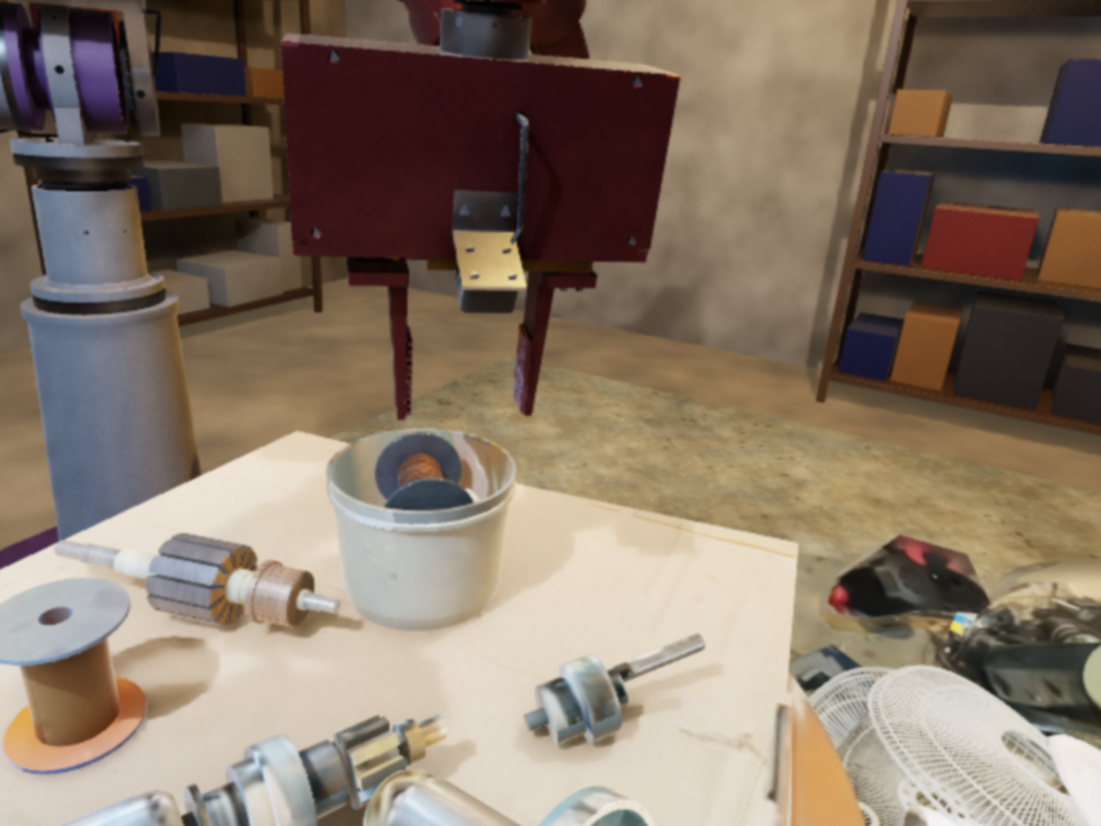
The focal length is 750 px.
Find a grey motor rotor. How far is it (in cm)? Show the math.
Pixel: (190, 561)
Edges: (189, 617), (205, 536)
Span in pixels = √((205 − 189)² + (617 − 536)²) = 83 px
True span ≈ 4.6 cm
Depth = focal length × true span ÷ span in pixels = 750 × 4.6 ÷ 83 = 41.6 cm
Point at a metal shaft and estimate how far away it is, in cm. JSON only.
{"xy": [586, 694], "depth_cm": 35.6}
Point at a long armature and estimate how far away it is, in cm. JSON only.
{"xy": [260, 818], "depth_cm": 28.0}
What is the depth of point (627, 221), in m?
0.344
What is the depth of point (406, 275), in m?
0.335
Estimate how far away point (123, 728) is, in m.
0.356
